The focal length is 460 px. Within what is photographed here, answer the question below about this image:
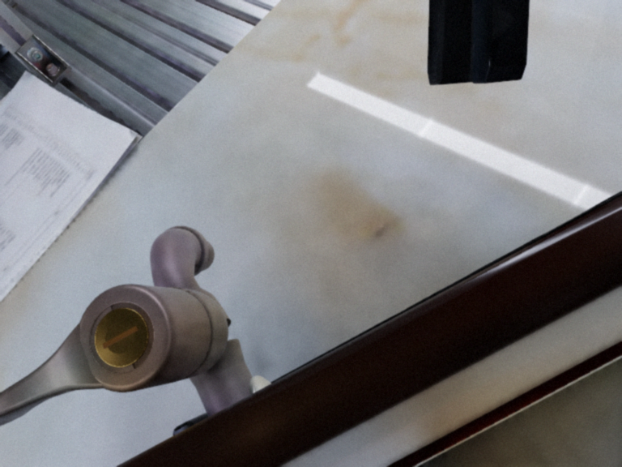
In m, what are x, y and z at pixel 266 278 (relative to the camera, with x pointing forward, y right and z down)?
(0.316, -0.030, 0.031)

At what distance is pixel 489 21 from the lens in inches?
5.96

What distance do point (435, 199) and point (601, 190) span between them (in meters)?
0.096

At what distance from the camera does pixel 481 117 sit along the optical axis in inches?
12.77

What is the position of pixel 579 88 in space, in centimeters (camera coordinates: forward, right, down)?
(31.2, 18.2, -9.8)

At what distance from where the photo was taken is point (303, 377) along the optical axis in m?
0.073

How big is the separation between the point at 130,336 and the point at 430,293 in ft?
0.663

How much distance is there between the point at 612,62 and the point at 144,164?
36.6cm

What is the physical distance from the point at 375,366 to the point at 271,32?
1.378 ft

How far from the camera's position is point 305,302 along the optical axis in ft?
0.982

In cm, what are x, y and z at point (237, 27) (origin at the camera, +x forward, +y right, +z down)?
(45.3, -7.2, -20.3)

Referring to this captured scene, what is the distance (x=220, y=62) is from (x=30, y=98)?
0.713 feet

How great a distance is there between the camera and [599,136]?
0.293 metres

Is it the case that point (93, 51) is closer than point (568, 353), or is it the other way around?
point (568, 353)

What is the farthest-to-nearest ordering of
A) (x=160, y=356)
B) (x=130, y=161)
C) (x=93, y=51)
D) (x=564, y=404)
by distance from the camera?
(x=93, y=51)
(x=130, y=161)
(x=564, y=404)
(x=160, y=356)

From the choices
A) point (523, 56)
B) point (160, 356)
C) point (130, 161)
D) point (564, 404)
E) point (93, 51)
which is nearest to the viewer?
point (160, 356)

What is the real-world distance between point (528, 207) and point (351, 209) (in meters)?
0.112

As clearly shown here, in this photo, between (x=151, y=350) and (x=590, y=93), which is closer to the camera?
(x=151, y=350)

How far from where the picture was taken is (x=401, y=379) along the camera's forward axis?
2.73 inches

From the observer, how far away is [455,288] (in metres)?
0.073

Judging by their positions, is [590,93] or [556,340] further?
[590,93]

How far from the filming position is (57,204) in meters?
0.406

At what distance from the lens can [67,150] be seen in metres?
0.432
